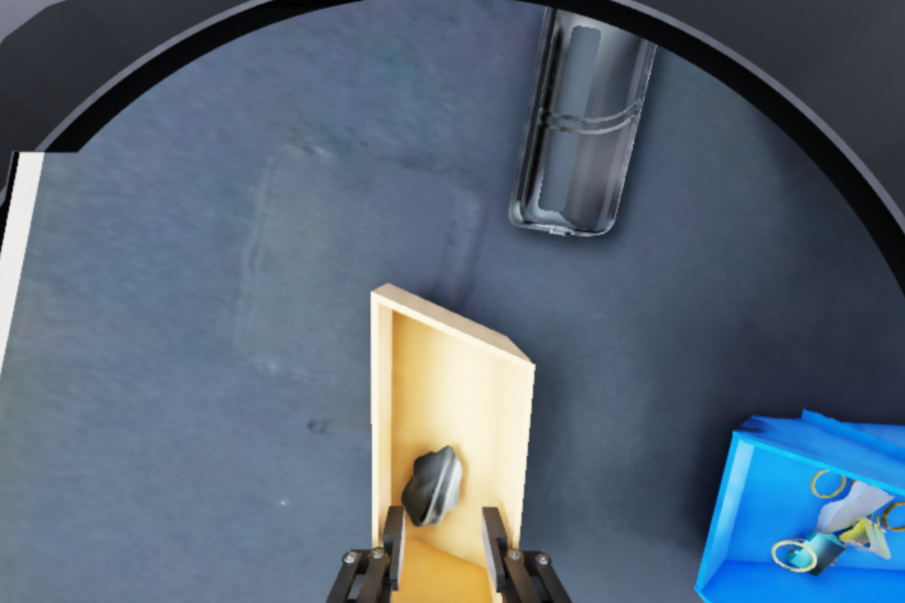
Is the separation between the teal binder clip located at (814, 541) and the tool tip below 20 cm? (yes/no)
No.
How deep is the light grey flat scrap located at (835, 519) relative to the fingertips, in the gripper's pointing direction, in centimetres? Tell me briefly.
Something like 5 cm.
For alignment with the yellow binder clip located at (874, 533), is a rightward move of the end effector required? (yes/no)
Yes.
The dark crumpled wrapper is the target. How far do I shift sideways and vertically to align, in centimetres? Reply in plain English.
0 cm left and 1 cm up to line up with the dark crumpled wrapper.
How far forward of the tool tip is the yellow binder clip located at (874, 533), along the tool axis, in centimetres? Tell me briefly.
Roughly 5 cm ahead of the tips.
Based on this wrist cam shot, is the light grey flat scrap located at (835, 519) left of where the TCP is now? (yes/no)
No.
